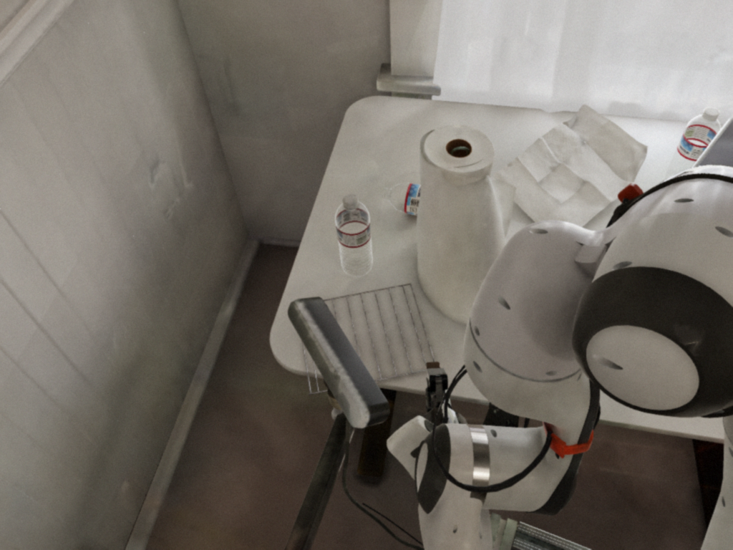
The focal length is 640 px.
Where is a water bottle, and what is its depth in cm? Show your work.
Position in the image: (349, 230)
Endpoints: (338, 241), (371, 238)
Apparent size = √((371 - 338)² + (241 - 238)²) = 33 px
Real size ≈ 6.2 cm
Distance = focal length · real size / apparent size = 640 · 6.2 / 33 = 120.2 cm
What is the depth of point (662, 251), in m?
0.409
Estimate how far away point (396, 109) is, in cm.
158.9
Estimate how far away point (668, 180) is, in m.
0.495
